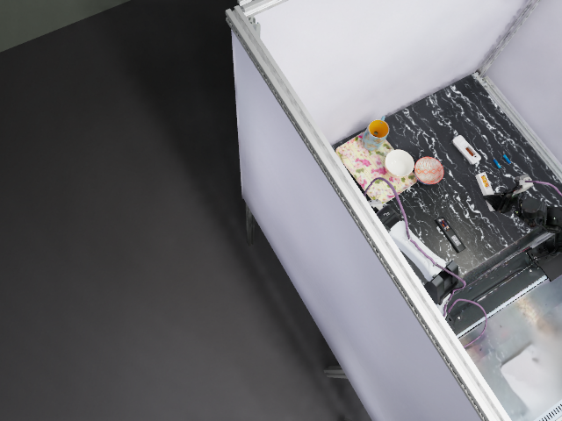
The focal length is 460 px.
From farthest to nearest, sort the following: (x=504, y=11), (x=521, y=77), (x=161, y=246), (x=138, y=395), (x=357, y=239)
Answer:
(x=161, y=246), (x=138, y=395), (x=521, y=77), (x=504, y=11), (x=357, y=239)

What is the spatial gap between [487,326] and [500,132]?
82.5 centimetres

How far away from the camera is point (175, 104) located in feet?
9.047

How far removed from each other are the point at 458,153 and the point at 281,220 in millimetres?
918

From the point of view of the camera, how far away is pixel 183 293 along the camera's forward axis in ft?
7.846

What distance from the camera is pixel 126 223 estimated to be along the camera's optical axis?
249.9 cm

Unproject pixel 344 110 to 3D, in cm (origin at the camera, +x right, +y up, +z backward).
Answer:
(23.3, 36.7, -166.8)

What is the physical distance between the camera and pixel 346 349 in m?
1.457

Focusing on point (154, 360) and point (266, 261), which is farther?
point (266, 261)

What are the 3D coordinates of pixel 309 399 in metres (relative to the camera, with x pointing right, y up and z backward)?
(0.141, -0.935, -2.257)

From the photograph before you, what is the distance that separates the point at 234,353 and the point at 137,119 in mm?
1457

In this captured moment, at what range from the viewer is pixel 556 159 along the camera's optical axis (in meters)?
1.947

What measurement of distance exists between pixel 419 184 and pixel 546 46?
28.10 inches

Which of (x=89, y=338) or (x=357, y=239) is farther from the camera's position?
(x=89, y=338)

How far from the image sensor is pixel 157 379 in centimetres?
224.8

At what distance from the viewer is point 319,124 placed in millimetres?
1650

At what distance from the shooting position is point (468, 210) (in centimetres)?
181.4
